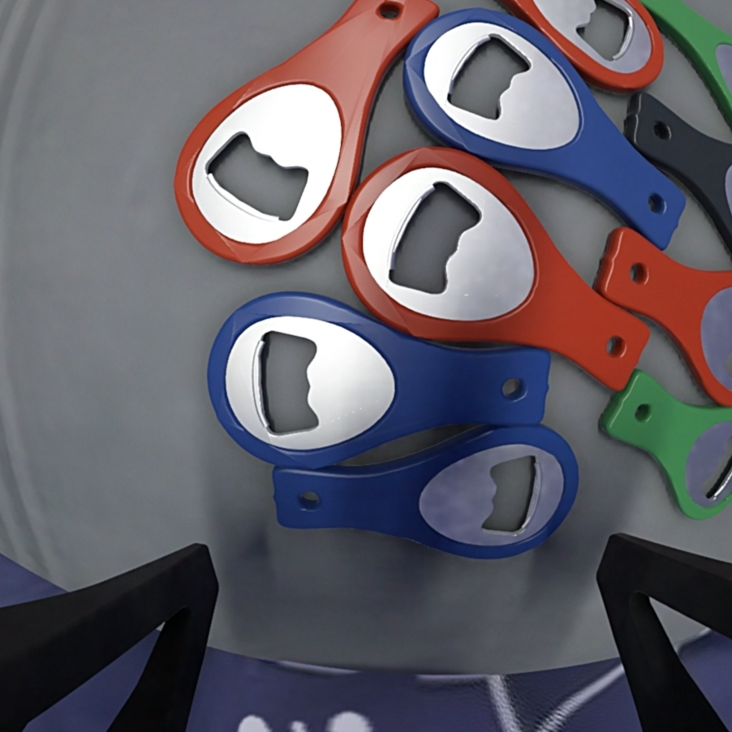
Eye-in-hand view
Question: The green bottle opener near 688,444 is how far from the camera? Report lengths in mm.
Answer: 106

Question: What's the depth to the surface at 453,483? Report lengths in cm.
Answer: 11.1

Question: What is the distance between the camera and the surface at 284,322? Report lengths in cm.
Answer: 10.1

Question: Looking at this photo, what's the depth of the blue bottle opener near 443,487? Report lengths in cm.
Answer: 11.1

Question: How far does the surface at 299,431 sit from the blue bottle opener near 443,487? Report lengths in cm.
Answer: 4.4

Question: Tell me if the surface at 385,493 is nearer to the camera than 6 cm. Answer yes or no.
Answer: No

